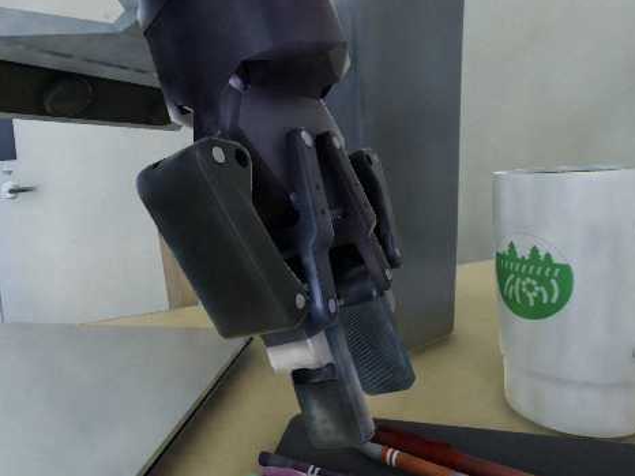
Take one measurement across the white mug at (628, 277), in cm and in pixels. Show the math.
Physical size ≈ 14.7 cm
Endpoints: (628, 165), (628, 434)
Size in the image = 434 - 165 = 269 px
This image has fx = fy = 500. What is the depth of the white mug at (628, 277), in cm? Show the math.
Distance = focal length × physical size / size in the image = 500 × 14.7 / 269 = 27.3 cm
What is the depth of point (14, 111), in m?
0.207
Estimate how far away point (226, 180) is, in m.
0.135
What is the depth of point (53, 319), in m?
1.838
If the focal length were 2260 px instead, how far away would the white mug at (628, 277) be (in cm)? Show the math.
Distance = focal length × physical size / size in the image = 2260 × 14.7 / 269 = 123.5 cm
